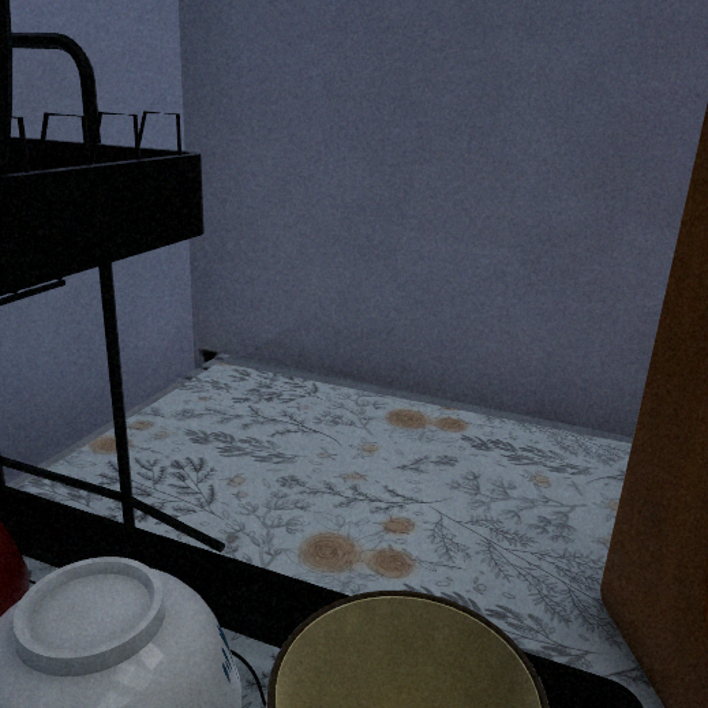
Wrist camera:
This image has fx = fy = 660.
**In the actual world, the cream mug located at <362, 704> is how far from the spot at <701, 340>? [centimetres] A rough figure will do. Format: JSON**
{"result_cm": 21}

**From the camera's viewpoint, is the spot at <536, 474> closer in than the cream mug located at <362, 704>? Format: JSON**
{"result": false}

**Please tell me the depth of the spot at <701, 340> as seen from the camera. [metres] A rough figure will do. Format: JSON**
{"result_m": 0.30}

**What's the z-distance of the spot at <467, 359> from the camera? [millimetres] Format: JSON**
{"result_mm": 654}

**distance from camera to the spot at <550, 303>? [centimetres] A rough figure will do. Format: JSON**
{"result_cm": 60}

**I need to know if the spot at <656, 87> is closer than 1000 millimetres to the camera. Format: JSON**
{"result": true}

